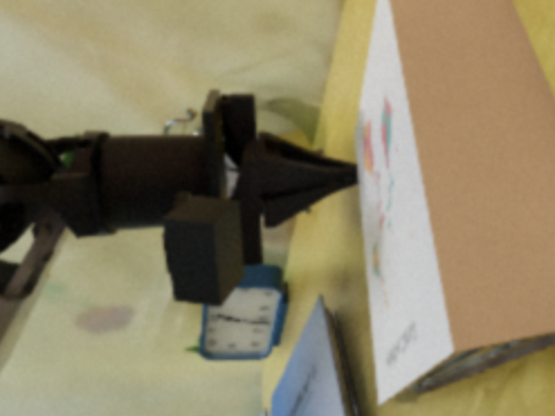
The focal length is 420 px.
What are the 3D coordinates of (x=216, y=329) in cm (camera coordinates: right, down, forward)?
(-5.8, 16.0, 62.4)

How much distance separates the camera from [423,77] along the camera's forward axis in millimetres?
146

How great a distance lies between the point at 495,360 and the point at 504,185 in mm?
63

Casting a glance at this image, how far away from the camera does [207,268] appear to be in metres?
0.202

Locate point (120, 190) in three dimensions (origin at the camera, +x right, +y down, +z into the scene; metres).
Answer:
(-0.074, -0.011, 0.265)

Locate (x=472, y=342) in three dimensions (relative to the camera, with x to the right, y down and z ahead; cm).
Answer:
(5.2, 3.5, 10.0)

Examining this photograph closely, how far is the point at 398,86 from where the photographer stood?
0.524 feet

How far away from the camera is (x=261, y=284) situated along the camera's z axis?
0.568 metres

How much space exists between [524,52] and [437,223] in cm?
6.8

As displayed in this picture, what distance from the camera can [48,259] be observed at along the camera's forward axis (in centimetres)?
29.0

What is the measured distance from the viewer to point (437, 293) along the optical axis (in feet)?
0.380

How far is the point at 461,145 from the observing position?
124mm

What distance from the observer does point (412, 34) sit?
6.24 inches

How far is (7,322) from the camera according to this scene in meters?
0.271
